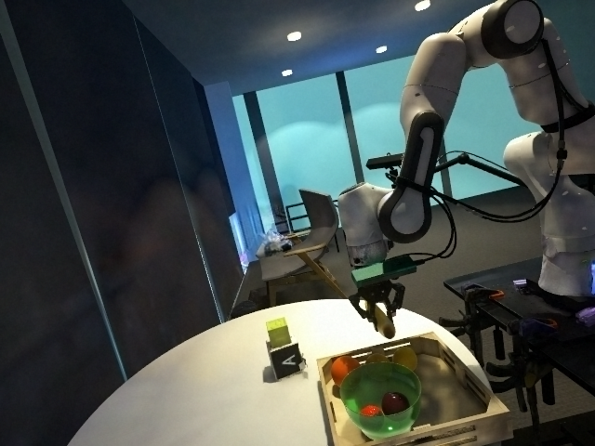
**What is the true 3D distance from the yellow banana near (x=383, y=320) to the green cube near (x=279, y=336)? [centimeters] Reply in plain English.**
Looks like 27.0 cm.

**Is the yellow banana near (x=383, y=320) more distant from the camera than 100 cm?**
no

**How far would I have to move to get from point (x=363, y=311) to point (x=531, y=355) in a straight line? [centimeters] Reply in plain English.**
I get 38.8 cm.

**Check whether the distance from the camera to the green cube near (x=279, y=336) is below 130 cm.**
yes

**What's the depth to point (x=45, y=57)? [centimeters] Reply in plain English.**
The depth is 130.7 cm.

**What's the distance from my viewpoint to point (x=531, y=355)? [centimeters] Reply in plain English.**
It's roughly 76.6 cm from the lens.

